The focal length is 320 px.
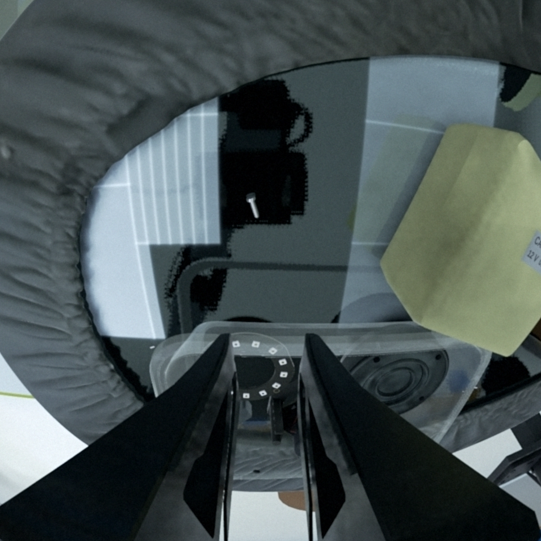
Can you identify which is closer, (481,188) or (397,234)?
(481,188)

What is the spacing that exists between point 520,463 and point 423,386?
347mm

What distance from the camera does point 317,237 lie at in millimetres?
154

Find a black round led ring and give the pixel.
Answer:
(280, 365)

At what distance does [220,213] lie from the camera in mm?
146

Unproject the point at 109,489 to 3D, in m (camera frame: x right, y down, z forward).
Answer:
(-0.022, 0.029, 0.033)

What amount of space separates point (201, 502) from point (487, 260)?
119 mm

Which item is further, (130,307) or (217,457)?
(130,307)

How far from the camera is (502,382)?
0.231 meters

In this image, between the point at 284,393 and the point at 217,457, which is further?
the point at 284,393

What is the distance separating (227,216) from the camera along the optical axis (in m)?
0.147

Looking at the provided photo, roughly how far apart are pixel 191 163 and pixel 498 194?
12.3 cm

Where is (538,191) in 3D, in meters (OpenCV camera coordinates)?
(0.096, -0.028, 0.085)

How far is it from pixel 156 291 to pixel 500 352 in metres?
0.178

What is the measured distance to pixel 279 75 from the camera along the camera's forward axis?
118 mm

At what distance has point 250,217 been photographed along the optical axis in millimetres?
148

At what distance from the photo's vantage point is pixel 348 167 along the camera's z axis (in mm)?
138

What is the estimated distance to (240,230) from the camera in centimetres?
15.1
